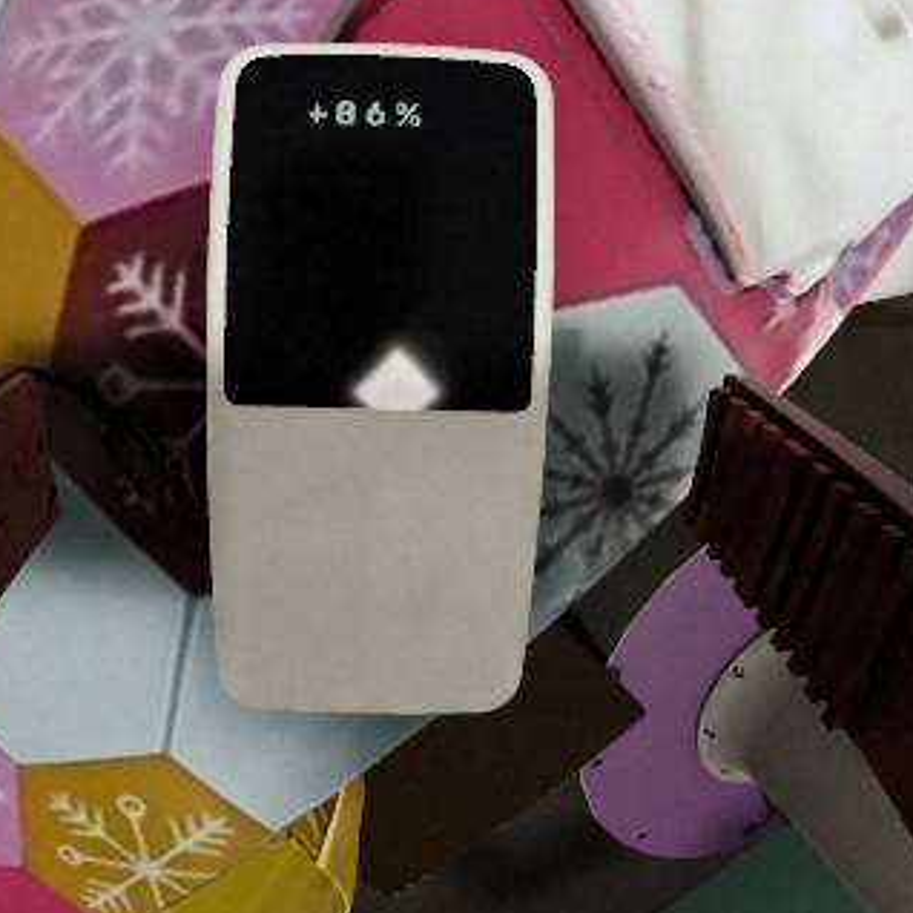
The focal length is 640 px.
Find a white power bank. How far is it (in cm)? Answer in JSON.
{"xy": [328, 403], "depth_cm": 11.9}
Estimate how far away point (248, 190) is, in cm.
11.2
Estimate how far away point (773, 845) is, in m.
1.005
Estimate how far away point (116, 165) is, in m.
0.140
